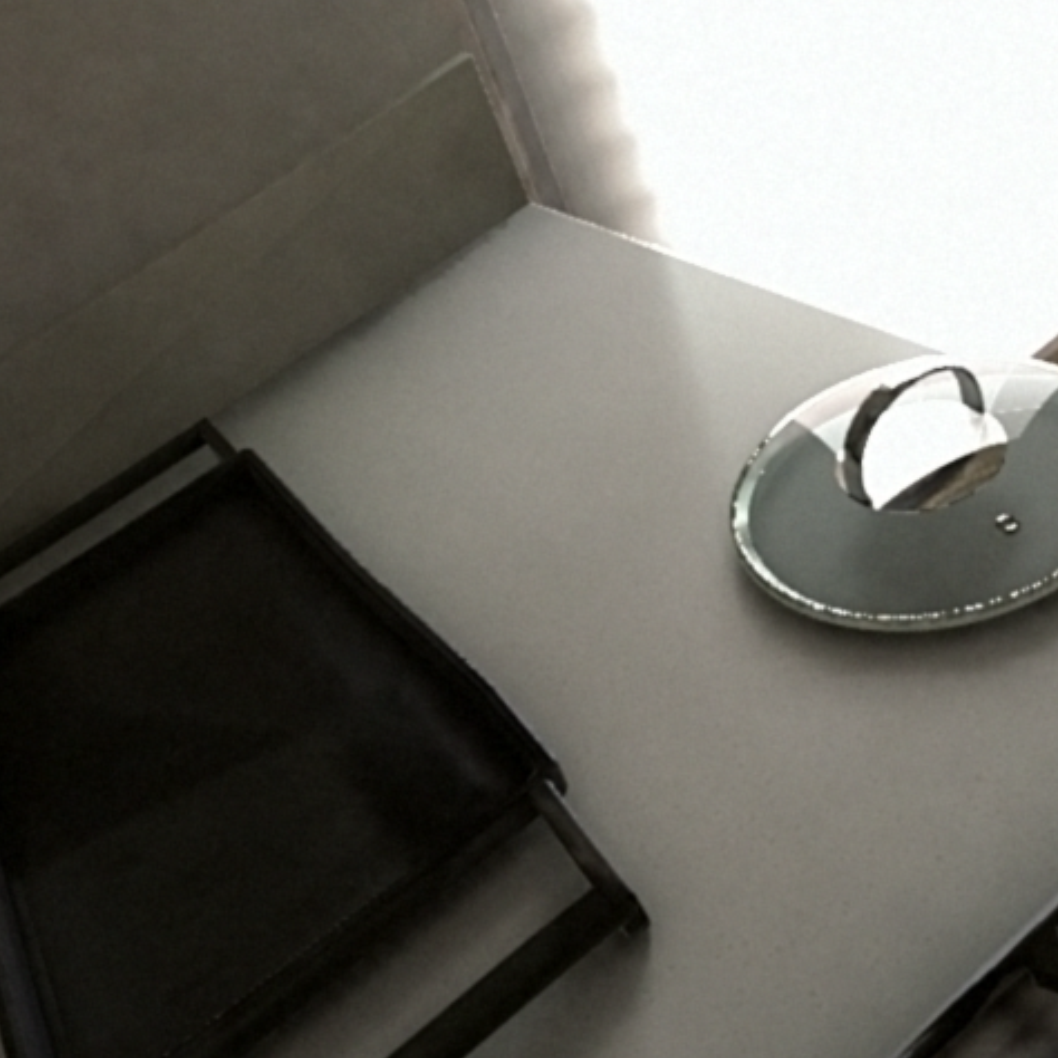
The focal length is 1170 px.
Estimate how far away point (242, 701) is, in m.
0.573
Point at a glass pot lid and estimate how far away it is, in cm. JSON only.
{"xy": [920, 507], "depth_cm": 48.6}
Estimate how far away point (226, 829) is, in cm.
51.5
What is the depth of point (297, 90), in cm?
77.7
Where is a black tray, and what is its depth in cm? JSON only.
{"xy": [239, 657], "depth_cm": 59.8}
